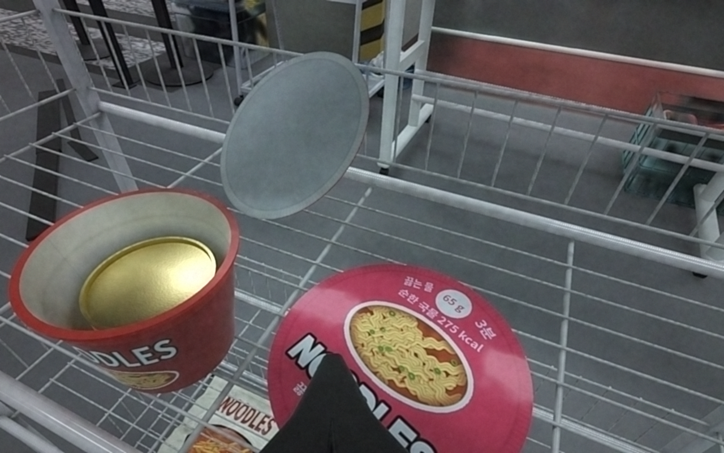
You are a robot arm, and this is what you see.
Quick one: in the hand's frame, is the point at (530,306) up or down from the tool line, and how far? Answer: 0.068m down
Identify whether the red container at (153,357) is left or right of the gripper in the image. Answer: Left
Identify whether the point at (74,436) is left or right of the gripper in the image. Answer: Left
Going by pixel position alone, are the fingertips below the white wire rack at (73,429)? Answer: No
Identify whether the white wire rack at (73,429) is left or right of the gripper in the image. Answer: Left
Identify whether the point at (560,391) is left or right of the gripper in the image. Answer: Right
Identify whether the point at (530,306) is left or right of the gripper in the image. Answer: Right
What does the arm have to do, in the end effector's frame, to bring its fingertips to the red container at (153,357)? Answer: 0.079m to the left, 0.042m down and 0.059m forward
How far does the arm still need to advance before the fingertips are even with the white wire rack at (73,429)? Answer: 0.057m
